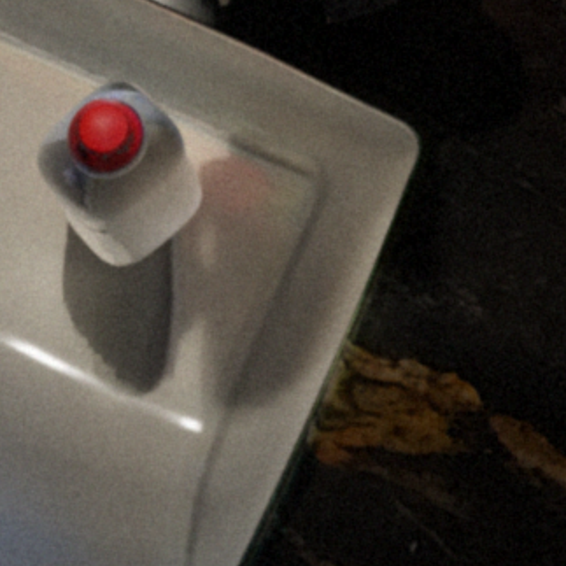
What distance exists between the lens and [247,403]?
1.11 metres

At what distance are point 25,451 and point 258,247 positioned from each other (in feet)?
0.62

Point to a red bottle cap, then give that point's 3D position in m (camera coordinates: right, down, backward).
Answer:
(116, 123), at (-0.079, -0.075, -0.869)

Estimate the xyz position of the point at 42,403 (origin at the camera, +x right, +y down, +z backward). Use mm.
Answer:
(-146, 74, -1104)

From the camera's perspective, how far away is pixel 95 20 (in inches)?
43.00

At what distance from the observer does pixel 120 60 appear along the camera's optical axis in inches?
43.90

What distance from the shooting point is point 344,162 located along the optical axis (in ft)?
3.65

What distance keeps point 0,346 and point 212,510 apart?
16.6cm

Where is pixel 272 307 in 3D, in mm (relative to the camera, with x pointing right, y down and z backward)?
(-6, 15, -1118)

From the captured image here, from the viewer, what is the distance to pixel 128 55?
43.70 inches

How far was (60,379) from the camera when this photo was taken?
3.646 feet

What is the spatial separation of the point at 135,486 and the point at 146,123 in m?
0.27

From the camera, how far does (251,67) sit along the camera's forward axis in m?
1.05

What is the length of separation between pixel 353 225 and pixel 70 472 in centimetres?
22.8

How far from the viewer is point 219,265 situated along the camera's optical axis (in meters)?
1.12
